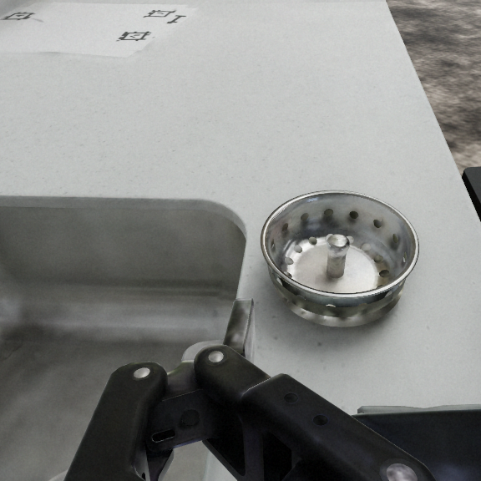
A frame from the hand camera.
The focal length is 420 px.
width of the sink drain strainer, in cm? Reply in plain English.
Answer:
The width across the sink drain strainer works out to 7.5 centimetres.
